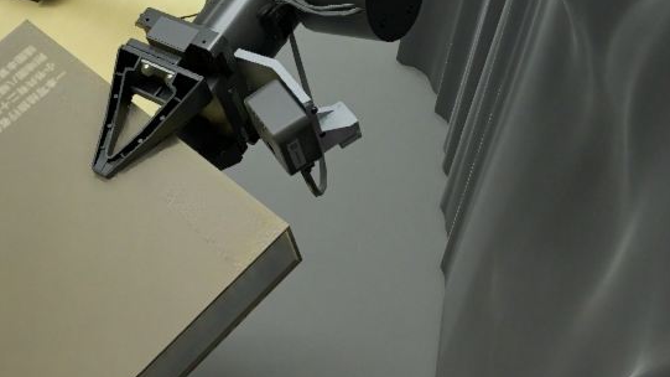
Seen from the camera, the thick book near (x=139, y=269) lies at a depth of 441 mm.
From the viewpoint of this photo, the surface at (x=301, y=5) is 492 mm away.
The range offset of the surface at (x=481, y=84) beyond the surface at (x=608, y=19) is 721 mm.
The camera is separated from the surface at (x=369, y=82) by 2142 mm.
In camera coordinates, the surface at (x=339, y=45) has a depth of 2265 mm.
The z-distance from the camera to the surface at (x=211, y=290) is 428 mm.
